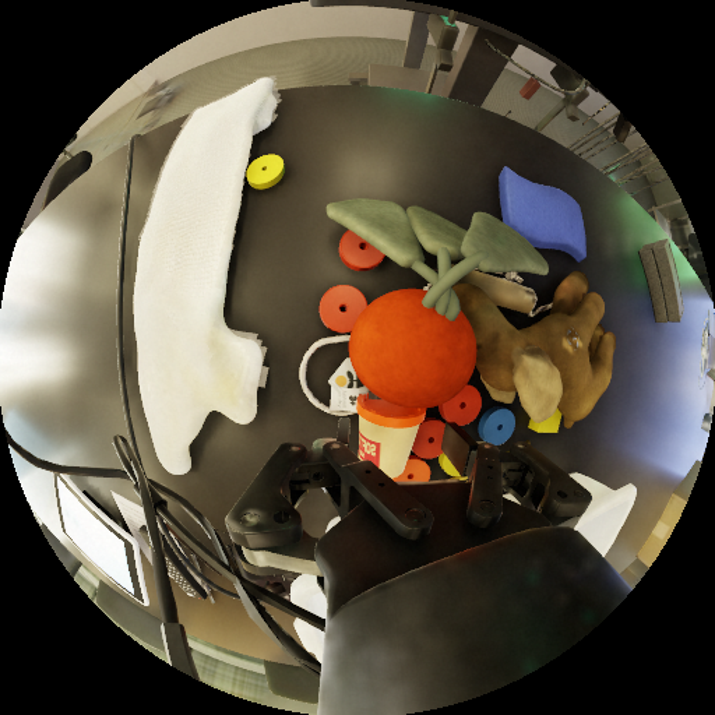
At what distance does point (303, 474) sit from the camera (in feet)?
0.34

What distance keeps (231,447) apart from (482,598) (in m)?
0.23

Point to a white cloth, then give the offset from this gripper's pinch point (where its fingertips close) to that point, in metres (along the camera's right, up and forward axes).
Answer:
[171,383], offset (-0.162, 0.031, -0.021)

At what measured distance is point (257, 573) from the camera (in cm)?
5.7

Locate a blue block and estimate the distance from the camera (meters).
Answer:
(555,222), 0.164 meters

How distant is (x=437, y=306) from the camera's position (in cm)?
12.2

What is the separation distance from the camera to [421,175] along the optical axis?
0.579ft

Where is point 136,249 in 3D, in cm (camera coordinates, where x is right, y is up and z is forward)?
(-24.3, 11.9, 17.7)

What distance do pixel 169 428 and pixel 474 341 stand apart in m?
0.23

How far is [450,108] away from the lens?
16.4 cm

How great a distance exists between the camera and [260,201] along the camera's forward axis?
0.18m

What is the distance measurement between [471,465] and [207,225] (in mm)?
255

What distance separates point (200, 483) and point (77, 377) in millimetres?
258

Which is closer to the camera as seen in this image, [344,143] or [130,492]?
[344,143]

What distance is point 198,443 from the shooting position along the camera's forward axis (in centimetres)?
20.0

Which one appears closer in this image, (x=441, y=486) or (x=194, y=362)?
(x=441, y=486)

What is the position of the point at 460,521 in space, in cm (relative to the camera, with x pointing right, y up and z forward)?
(3.4, -5.5, 6.5)

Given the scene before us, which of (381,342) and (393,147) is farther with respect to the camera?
(393,147)

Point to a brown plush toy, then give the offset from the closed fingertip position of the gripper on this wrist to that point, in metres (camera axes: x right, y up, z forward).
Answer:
(569, 348), offset (0.136, 0.057, -0.023)

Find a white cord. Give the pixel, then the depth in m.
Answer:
(338, 340), 0.186 m

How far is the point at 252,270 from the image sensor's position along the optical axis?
7.25 inches
